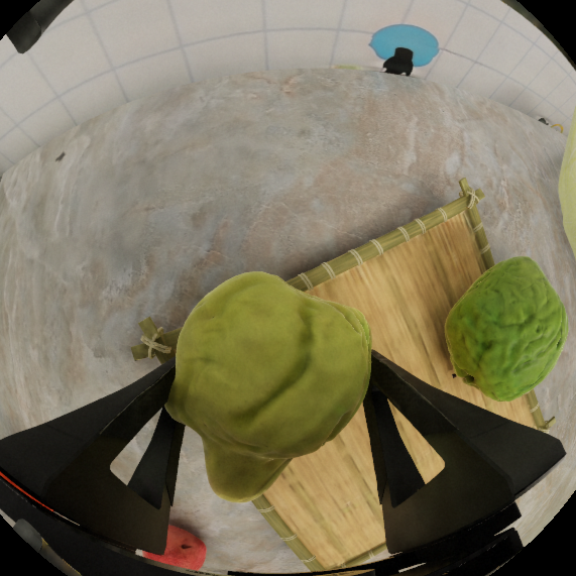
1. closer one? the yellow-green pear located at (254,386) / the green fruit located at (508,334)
the yellow-green pear
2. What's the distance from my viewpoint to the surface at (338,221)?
14.9 cm
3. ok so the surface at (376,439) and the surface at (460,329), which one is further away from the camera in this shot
the surface at (460,329)
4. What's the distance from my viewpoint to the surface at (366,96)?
17.0 cm
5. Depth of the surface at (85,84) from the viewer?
13.0 cm
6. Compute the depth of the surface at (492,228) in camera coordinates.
15.7 cm
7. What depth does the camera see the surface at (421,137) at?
16.6 cm
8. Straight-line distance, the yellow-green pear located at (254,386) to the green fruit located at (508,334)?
10.5 cm
